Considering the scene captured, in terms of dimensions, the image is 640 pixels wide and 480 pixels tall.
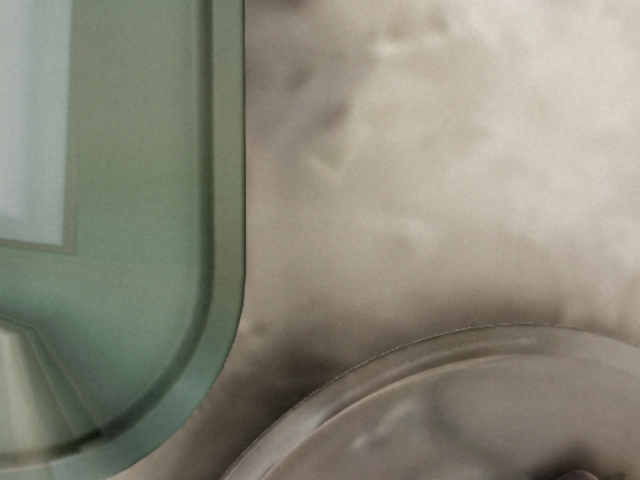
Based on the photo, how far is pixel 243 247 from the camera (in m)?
0.160

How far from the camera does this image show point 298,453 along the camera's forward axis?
0.232 m

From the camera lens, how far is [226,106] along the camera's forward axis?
0.516ft

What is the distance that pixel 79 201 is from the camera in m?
0.157

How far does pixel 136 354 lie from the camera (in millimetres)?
160

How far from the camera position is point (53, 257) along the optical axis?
0.156m

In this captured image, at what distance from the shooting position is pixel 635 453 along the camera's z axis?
25.3 centimetres

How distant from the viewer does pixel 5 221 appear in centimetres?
15.5

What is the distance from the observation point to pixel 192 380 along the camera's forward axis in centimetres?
15.9
